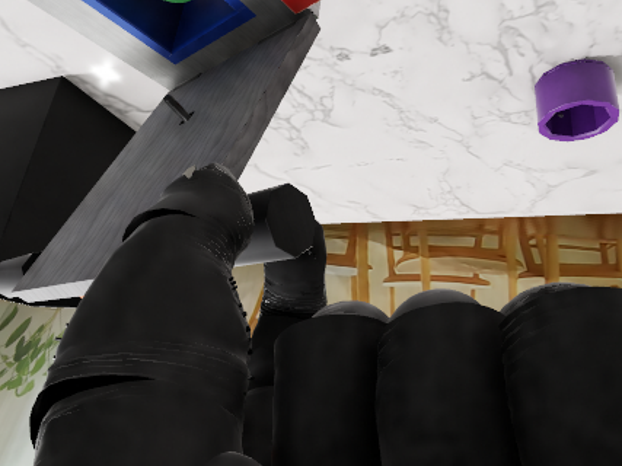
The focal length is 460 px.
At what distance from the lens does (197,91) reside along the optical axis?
22.1cm

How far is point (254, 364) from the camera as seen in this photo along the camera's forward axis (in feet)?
0.41

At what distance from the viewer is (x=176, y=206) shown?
0.08m

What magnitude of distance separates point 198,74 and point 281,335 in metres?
0.20

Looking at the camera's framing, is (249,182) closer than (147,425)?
No

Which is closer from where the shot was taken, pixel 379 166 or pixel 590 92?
pixel 590 92

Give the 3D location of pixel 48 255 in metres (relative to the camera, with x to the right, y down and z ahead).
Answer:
(-0.105, 0.009, 0.190)

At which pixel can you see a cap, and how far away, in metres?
(576, 102), 0.259 metres

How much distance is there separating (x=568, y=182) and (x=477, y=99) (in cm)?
15.9

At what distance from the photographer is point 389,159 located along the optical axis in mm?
408

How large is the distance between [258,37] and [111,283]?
0.17 m

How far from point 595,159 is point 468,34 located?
187 millimetres

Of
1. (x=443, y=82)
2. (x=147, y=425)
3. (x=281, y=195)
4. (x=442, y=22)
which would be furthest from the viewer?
(x=443, y=82)

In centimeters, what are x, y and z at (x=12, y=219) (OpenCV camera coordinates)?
(-19.3, -0.9, 30.8)

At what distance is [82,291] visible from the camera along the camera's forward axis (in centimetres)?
15.9

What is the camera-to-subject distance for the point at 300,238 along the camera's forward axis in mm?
112

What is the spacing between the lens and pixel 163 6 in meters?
0.23

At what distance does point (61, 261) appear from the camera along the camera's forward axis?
0.17 metres
